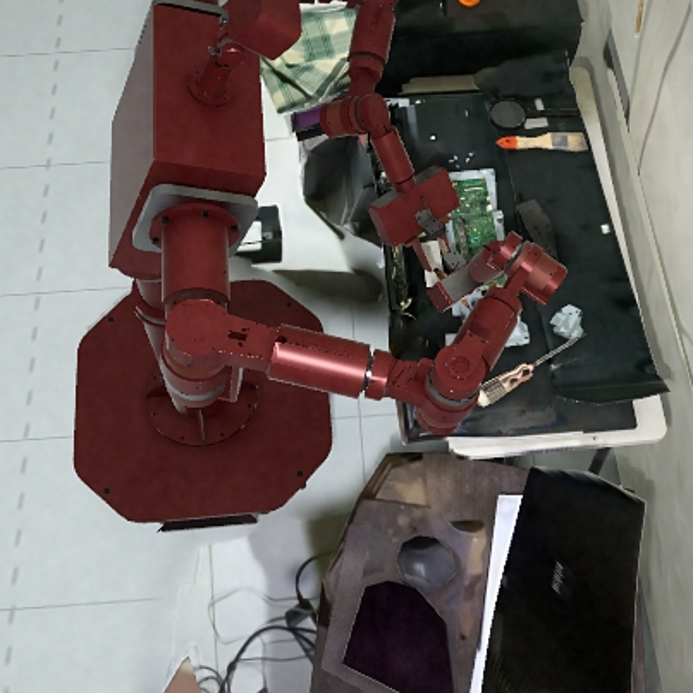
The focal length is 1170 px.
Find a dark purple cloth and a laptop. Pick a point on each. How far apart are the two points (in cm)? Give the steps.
Dark purple cloth: pixel (411, 654), depth ≈ 190.8 cm
Laptop: pixel (528, 633), depth ≈ 179.8 cm
Difference in the image plane ≈ 18.7 cm
Depth difference = 190.8 − 179.8 = 11.0 cm
Straight-line distance = √(difference in the image plane² + depth difference²) = √(18.7² + 11.0²) = 21.7 cm
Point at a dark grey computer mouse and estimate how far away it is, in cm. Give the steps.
Location: (413, 559)
Edge pixels: (402, 541), (445, 584)
Size in the image = √((445 − 402)² + (584 − 541)²) = 61 px
Real size ≈ 10.0 cm
Distance from the camera = focal length × real size ÷ size in the image = 1170 × 10.0 ÷ 61 = 191.8 cm
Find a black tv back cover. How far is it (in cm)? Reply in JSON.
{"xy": [621, 365], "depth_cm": 201.5}
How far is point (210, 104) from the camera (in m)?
1.674
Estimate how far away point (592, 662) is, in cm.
182.1
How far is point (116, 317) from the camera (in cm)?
270.4
